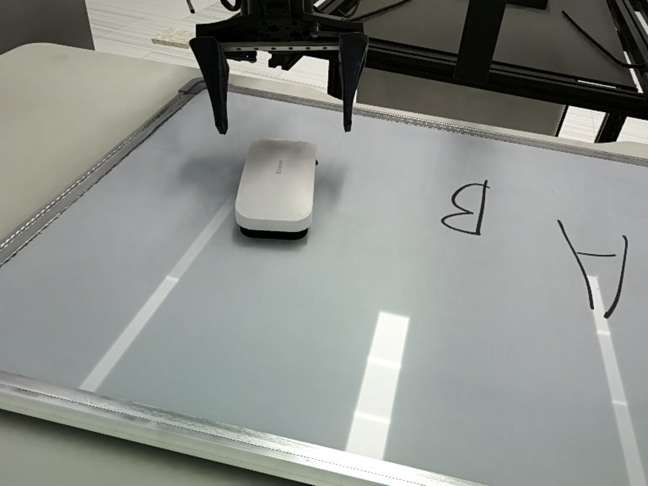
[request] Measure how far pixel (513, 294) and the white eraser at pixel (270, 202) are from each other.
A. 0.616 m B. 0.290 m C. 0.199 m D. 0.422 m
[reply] C
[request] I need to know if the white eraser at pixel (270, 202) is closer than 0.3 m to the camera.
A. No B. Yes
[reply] A
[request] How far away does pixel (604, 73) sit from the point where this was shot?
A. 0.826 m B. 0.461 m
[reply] A
